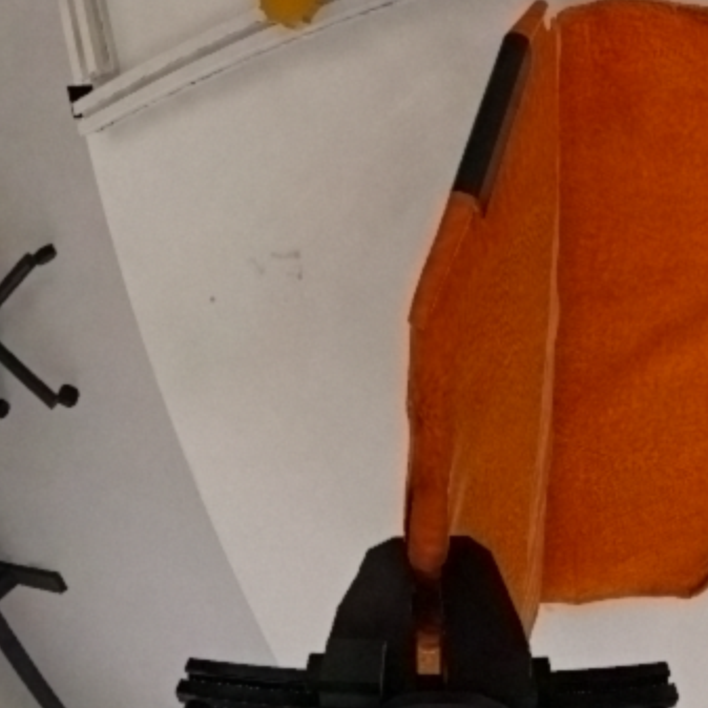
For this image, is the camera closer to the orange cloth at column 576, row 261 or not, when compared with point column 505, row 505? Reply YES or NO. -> NO
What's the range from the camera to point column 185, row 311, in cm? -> The camera is 36.3 cm from point column 185, row 311.
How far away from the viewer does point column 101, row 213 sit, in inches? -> The depth is 52.2 in.
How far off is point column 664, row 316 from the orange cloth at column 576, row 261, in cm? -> My estimate is 4.6 cm.
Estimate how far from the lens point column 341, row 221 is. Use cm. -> Roughly 30.4 cm.
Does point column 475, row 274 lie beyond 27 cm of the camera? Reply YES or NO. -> NO
